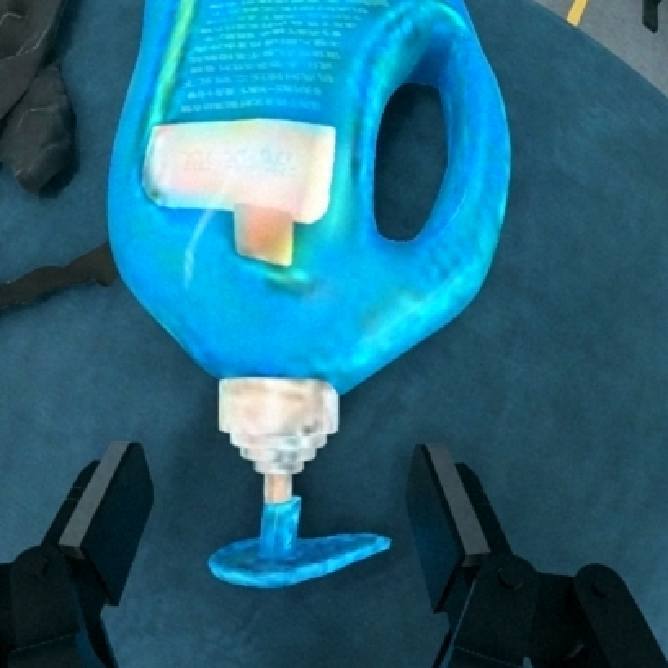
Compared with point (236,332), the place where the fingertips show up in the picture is lower.
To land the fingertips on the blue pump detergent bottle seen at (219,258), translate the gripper 14 millimeters to the left, 50 millimeters up and 22 millimeters forward.
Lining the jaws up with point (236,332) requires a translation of 10 millimeters to the left and 31 millimeters up.
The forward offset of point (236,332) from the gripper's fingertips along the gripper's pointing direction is 17 millimeters.
